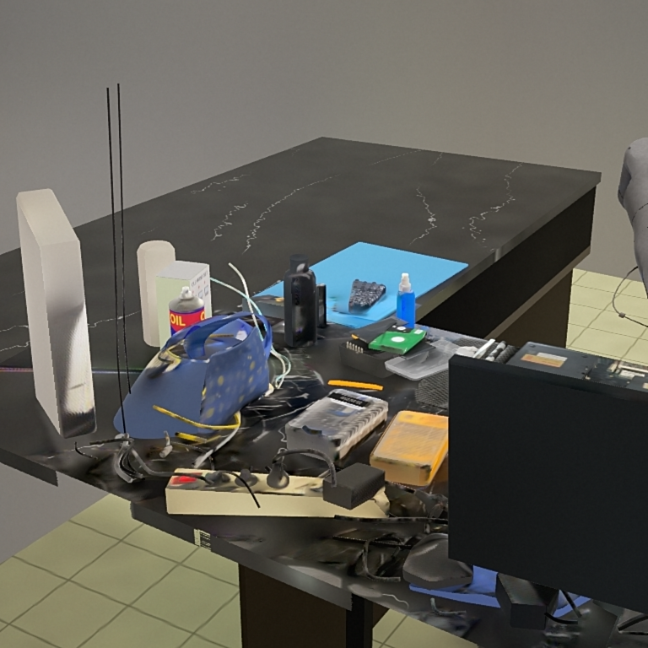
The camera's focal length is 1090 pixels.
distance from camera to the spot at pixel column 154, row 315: 2.1 m
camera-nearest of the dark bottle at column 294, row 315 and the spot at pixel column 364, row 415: the spot at pixel column 364, row 415
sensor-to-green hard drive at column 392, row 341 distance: 2.0 m
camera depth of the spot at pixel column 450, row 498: 1.3 m
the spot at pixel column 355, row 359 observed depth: 2.1 m
